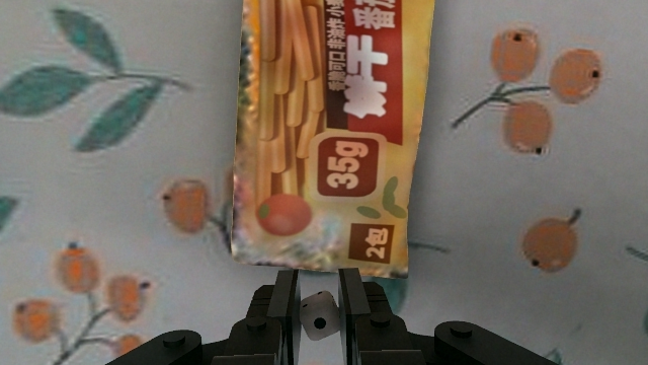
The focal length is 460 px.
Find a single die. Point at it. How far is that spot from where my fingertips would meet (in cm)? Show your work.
Where the fingertips would meet: pixel (319, 305), depth: about 15.1 cm
Single die: pixel (314, 322), depth: about 14.9 cm
Ahead = object depth - fingertip depth = 14.9 - 15.1 = -0.2 cm
Right of the fingertips: about -0.2 cm
Down from the fingertips: about 0.5 cm
Total distance = sqrt(ahead^2 + right^2 + down^2) = sqrt((-0.2)^2 + (-0.2)^2 + 0.5^2) = 0.6 cm
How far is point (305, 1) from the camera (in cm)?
17.1
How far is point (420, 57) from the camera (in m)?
0.175
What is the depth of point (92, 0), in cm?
19.4
